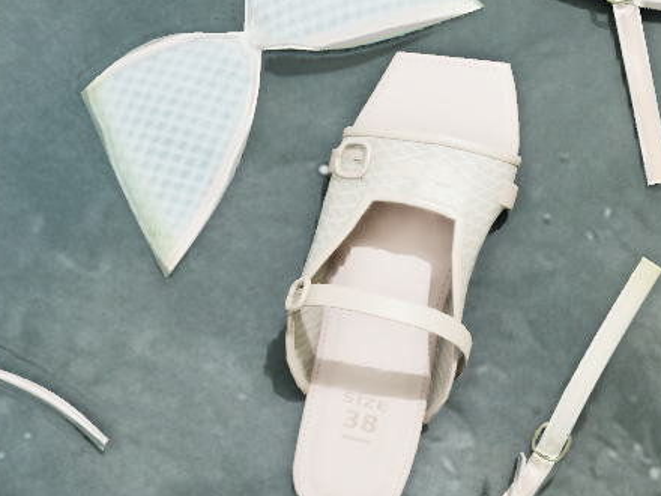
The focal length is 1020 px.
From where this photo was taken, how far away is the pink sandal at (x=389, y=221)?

534mm

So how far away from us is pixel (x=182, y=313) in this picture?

554mm

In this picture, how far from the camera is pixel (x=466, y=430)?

534mm

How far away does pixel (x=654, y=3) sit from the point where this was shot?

515mm

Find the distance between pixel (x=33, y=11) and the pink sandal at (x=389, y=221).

215mm

